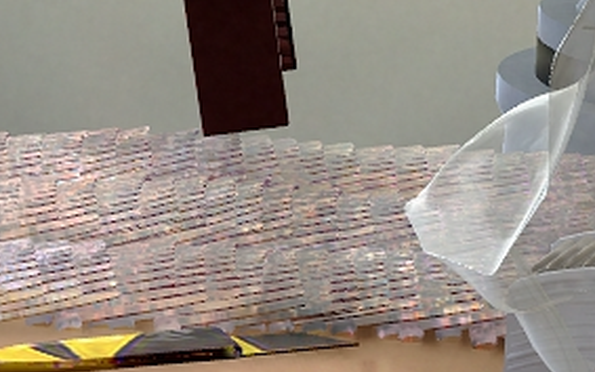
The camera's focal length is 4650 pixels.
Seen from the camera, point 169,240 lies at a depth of 1.33 metres.
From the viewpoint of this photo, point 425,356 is 1.28 metres away.
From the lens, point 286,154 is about 1.45 metres away.
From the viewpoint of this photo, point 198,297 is 1.29 metres away.
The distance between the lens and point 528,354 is 1.24 metres.
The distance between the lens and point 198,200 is 1.38 metres.
